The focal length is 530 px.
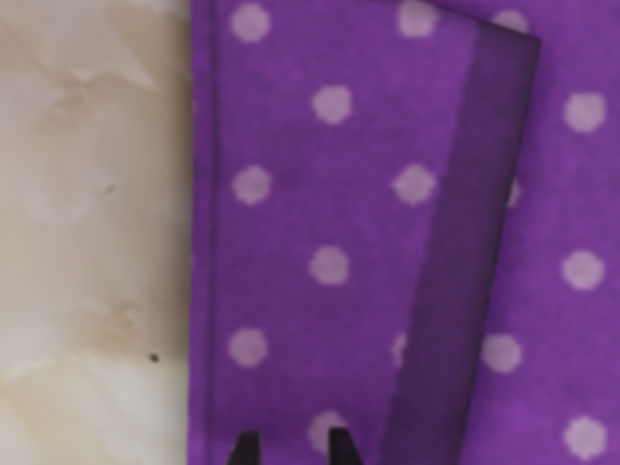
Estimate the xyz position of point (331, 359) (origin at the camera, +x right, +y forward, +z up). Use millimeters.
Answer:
(5, 116, -27)

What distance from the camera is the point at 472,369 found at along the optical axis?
4.47 inches

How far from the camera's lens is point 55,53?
4.99 inches

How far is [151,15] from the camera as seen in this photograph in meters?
0.124

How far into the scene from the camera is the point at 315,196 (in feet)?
0.382

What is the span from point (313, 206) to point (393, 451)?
2.18 inches

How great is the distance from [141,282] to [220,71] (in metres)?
0.055

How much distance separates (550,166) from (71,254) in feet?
0.380

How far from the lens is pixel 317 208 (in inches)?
4.58

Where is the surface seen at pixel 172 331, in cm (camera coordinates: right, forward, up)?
(-3.4, 13.2, -2.4)

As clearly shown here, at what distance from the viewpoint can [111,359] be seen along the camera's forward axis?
5.27 inches

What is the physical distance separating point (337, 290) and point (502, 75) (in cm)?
5.8

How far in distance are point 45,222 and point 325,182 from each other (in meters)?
0.072

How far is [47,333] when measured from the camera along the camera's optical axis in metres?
0.134

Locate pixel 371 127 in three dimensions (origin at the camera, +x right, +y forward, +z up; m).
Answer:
(0.014, 0.114, 0.023)

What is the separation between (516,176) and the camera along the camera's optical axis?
11.7 centimetres

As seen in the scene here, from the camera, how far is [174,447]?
0.444 feet

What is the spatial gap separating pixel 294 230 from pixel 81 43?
70 mm
